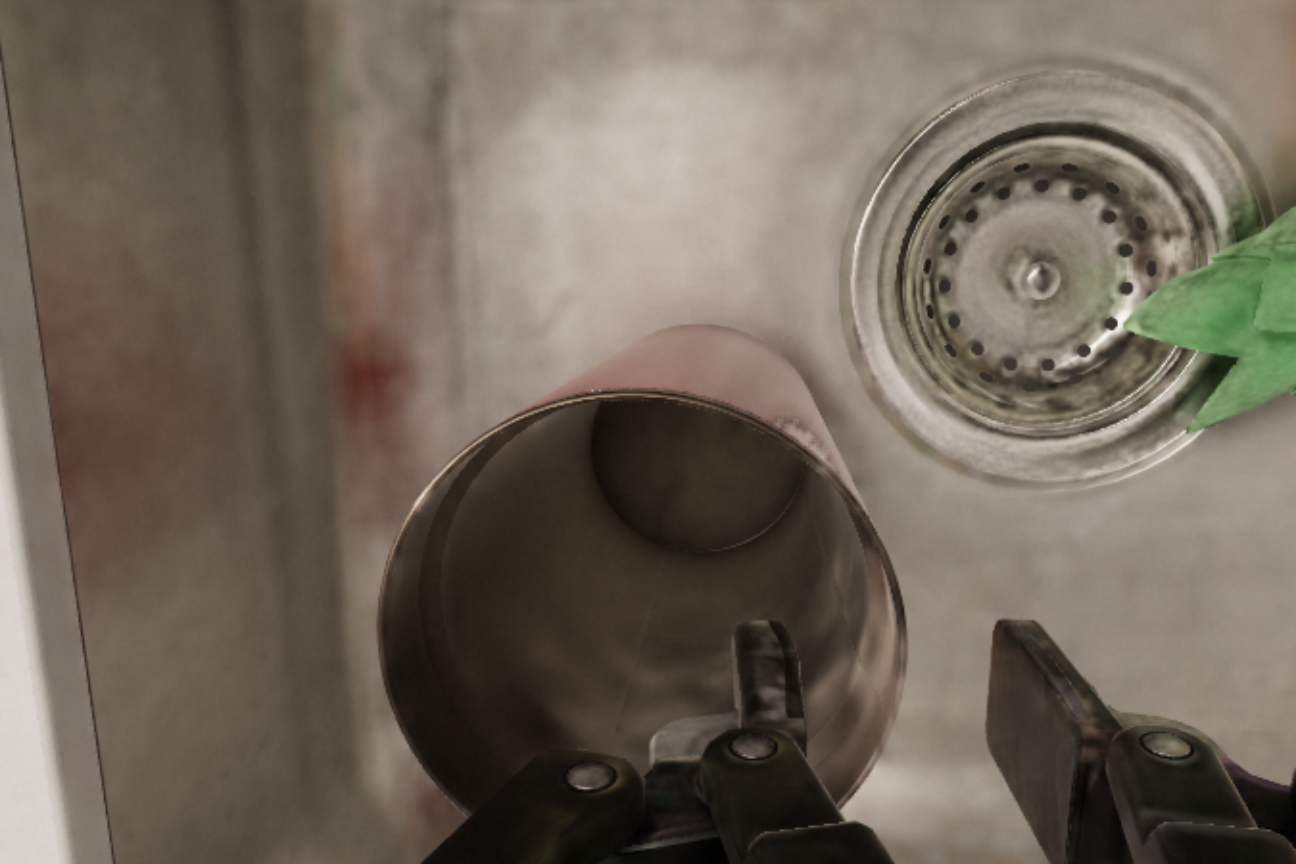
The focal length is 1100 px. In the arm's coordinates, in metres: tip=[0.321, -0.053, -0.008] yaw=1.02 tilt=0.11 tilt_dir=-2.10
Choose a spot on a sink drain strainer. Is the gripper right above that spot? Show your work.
Sink drain strainer: pixel (1030, 352)
Where the gripper would land: (874, 607)
Error right in the picture ≈ 0.054 m
Error up in the picture ≈ 0.024 m
Picture right, in the arm's axes = (cos(yaw), sin(yaw)) = (cos(1.02), sin(1.02)) = (0.523, 0.852)
Picture up, in the arm's axes = (-sin(yaw), cos(yaw)) = (-0.852, 0.523)
Move = error right · picture right + error up · picture up = 0.054 · (0.523, 0.852) + 0.024 · (-0.852, 0.523) = (0.008, 0.059) m
Target = tip + move = (0.321, -0.053) + (0.008, 0.059) = (0.329, 0.006) m
Length of the move = √(0.008² + 0.059²) = 0.060 m
Lined up (within 0.02 m)? 0.060 ≥ 0.02, so no
